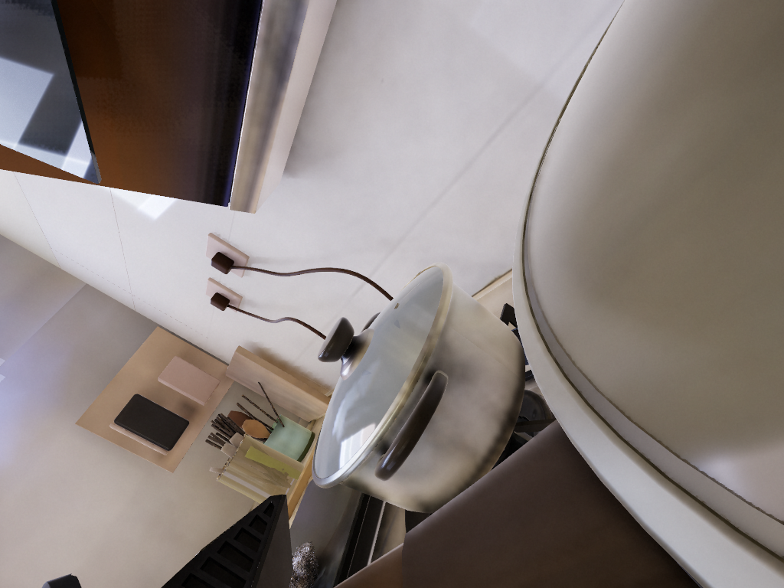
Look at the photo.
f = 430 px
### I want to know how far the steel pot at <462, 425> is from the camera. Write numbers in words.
two hundred ninety-four millimetres

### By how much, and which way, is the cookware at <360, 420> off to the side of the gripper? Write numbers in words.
left: twenty-six millimetres

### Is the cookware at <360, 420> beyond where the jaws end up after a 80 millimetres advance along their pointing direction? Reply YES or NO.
YES

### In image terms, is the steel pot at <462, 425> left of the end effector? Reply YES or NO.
NO

